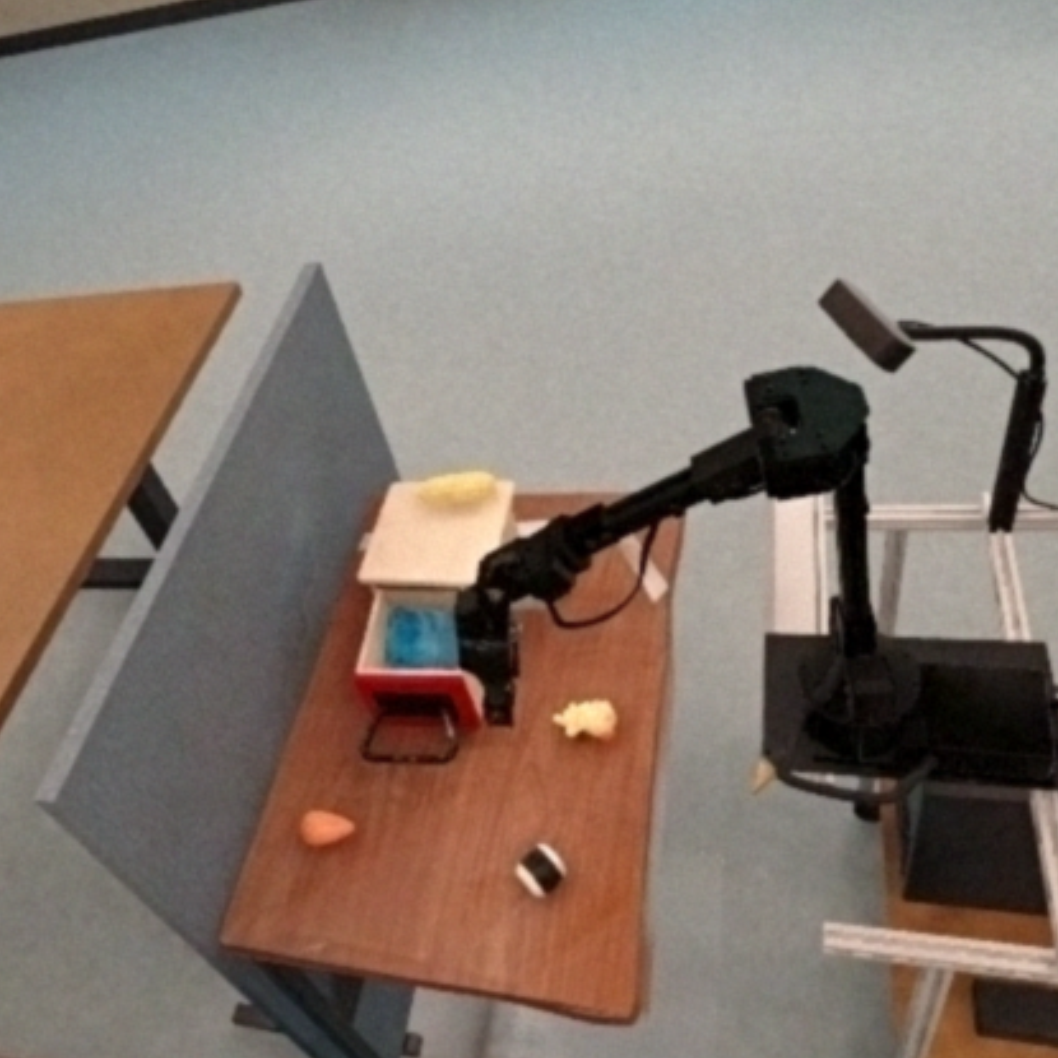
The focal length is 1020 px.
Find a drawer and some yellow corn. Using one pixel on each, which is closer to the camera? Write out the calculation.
Drawer: pixel (447, 697), depth ≈ 103.0 cm
Yellow corn: pixel (444, 493), depth ≈ 113.7 cm
Depths: 103.0 < 113.7
Closer: drawer
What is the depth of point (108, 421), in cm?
161.0
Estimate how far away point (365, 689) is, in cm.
105.1
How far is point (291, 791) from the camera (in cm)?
107.4
